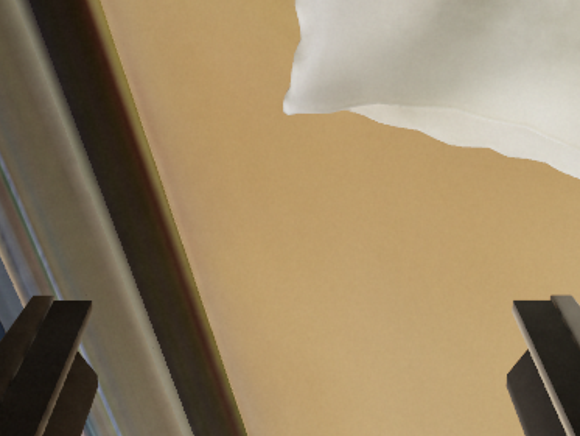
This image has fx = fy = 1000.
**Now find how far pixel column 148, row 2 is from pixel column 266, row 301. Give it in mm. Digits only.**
159

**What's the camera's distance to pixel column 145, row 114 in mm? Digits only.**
480

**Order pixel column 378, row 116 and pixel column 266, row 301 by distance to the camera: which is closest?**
pixel column 378, row 116

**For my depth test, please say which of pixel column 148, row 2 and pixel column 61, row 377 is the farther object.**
pixel column 148, row 2

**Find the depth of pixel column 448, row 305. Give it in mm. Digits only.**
405

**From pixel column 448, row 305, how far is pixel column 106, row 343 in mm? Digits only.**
204

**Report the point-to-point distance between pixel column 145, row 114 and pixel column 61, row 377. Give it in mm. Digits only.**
319

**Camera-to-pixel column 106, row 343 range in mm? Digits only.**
528

